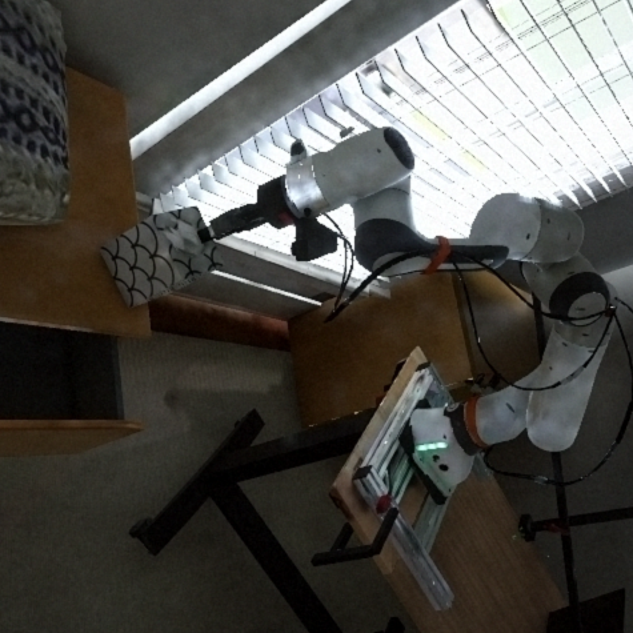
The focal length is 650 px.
camera proximity pixel [267, 536] vs the patterned tissue box at [149, 279]: the patterned tissue box at [149, 279]
the blind slat at [424, 48] z distance from camera: 1.14 m
pixel [248, 305] range from camera: 2.46 m
distance between the blind slat at [424, 48] and pixel [19, 529]: 1.43 m
pixel [268, 104] z-depth: 1.30 m
proximity winner pixel [19, 529] vs pixel [365, 537]: pixel [365, 537]
pixel [351, 481] range from camera: 1.37 m
est. distance pixel [365, 537] to pixel [351, 481]: 0.12 m
